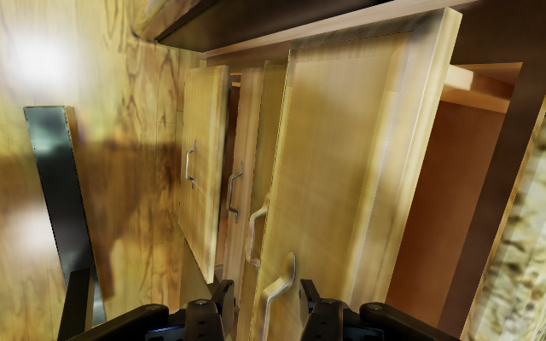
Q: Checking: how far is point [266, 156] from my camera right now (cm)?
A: 37.4 cm
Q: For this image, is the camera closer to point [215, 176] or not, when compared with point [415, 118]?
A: no
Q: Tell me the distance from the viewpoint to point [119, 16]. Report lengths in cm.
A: 74.4 cm
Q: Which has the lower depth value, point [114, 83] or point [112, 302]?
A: point [114, 83]
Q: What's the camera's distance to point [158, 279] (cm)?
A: 100.4 cm
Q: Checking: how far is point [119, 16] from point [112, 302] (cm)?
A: 88.2 cm
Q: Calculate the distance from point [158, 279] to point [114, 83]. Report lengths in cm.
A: 66.8 cm
